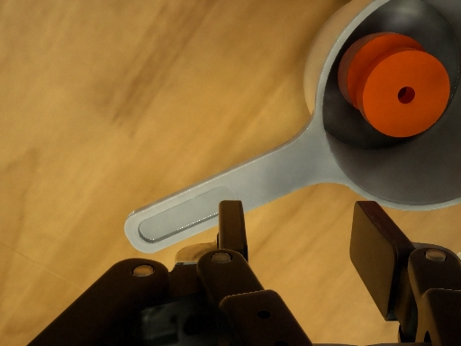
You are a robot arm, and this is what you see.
[request] Is point (456,151) at a distance of less than 2 in from the tips of the gripper fingers?
[reply] No
[request] My fingers need to get to the orange disc at (418,96). Left or right, up or down, forward or back, by how much each, in inches? No need to be exact. Use a full sentence.
[reply] To land the fingertips on the orange disc at (418,96), translate the gripper 2 in right, 1 in up and 2 in forward.
[request] how far do my fingers have to go to hit point (253,50), each way
I need it in inches. No need to be exact. Use a full sentence.
[reply] To bring the fingertips to point (253,50), the gripper must move 0 in left, 2 in up and 3 in forward.
[request] Say how far the tool tip is from point (157,42). I need it in inches. No need to be exact. Use a full sentence.
[reply] From the end effector fingertips to point (157,42) it is 4 in.
